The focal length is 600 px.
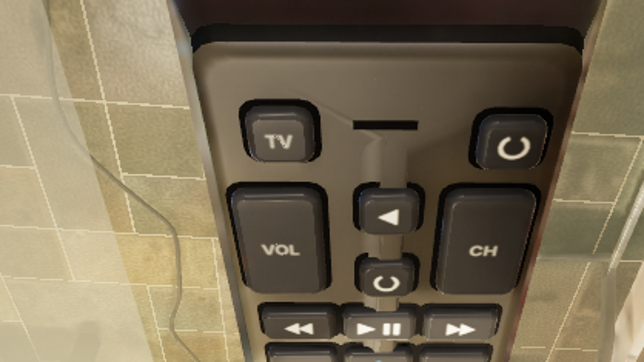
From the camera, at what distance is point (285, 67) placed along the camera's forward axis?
0.064m

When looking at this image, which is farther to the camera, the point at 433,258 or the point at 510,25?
the point at 433,258

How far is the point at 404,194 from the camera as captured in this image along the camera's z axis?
74 mm

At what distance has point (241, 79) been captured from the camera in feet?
0.214

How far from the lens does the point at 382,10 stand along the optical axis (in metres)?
0.063

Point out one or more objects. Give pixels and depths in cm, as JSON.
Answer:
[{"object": "remote control", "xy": [407, 93], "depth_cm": 6.5}]

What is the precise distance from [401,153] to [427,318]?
3.1cm

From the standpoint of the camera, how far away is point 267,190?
0.247 ft

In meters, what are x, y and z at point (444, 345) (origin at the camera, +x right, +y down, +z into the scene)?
(0.020, 0.026, 0.097)

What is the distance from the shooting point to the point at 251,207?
76 mm

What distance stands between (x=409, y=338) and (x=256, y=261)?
0.091ft

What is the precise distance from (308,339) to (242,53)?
0.163 feet

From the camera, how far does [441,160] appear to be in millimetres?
71

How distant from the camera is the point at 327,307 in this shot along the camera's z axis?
0.091 m

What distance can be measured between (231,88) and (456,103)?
25mm

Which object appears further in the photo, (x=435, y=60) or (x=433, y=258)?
(x=433, y=258)

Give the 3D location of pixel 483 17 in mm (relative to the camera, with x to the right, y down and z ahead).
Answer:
(17, -17, 62)
